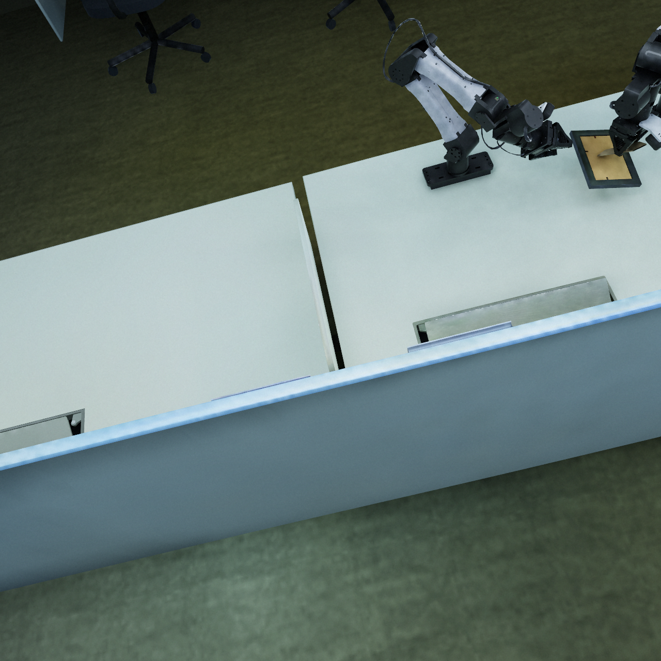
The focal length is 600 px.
[request] Point (570, 46) vs point (388, 176): is the first one nearer the camera?
[reply] No
[request] depth from camera for point (556, 505)
[reply] Approximately 2.01 m.
[request] How far off is point (371, 387) from whoever took this picture?
[reply] Maybe 1.29 m.
[request] Would point (588, 565) be more than 2.6 m from the camera in this shot?
[reply] No
[request] Give me the depth of point (189, 316).
[reply] Roughly 1.73 m.
